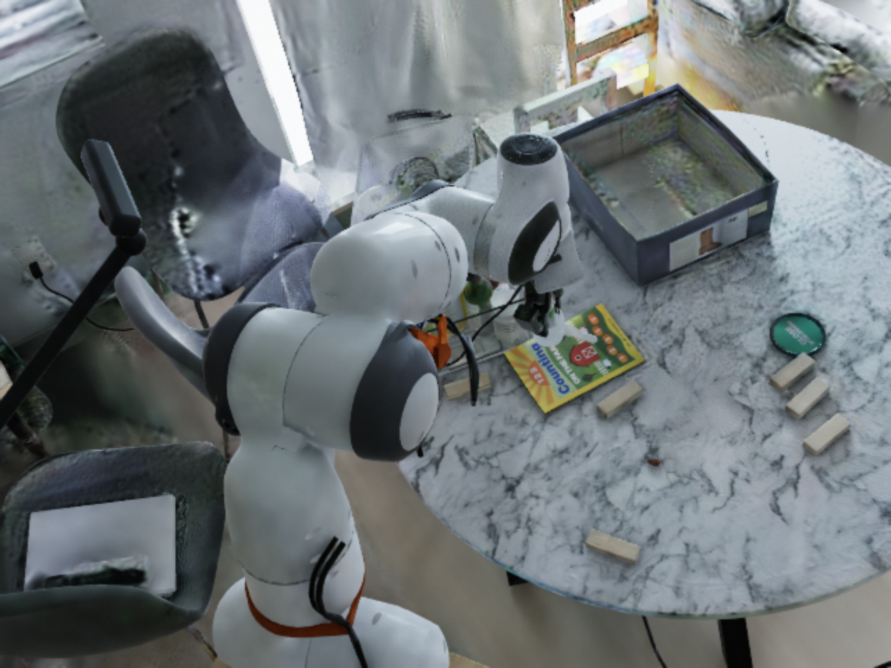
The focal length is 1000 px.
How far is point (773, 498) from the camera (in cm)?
145.9
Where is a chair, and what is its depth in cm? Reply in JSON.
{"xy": [183, 475], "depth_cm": 197.9}
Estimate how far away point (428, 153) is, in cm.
294.7
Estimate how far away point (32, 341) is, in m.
2.764
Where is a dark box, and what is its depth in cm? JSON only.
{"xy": [652, 171], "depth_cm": 188.9}
